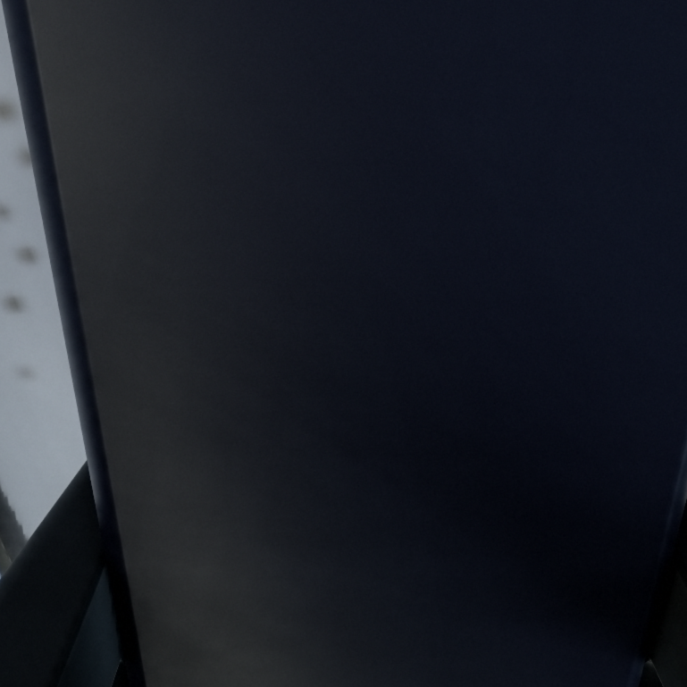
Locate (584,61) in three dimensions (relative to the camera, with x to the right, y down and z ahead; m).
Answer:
(0.010, -0.012, 0.059)

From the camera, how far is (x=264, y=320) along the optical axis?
0.068 m

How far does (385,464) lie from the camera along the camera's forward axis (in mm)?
76

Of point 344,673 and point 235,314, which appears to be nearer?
point 235,314

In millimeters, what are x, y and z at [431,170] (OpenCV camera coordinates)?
(4, -8, 62)

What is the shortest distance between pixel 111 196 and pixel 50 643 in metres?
0.026

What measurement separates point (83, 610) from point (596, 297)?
34 millimetres

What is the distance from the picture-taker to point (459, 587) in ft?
0.273

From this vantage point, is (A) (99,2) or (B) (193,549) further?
(B) (193,549)

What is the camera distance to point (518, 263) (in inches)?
2.60

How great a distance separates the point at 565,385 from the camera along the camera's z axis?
72mm

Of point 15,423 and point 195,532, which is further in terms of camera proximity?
point 15,423

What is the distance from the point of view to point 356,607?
0.277 feet

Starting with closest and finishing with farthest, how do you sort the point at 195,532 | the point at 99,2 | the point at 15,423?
the point at 99,2 → the point at 195,532 → the point at 15,423

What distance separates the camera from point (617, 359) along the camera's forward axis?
0.231ft

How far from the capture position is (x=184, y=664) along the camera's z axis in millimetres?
89

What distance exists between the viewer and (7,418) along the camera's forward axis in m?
0.157

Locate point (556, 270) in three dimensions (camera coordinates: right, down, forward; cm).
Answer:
(1.0, -0.4, 6.6)

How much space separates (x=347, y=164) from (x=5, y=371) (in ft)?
0.322

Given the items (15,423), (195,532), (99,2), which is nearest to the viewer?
(99,2)
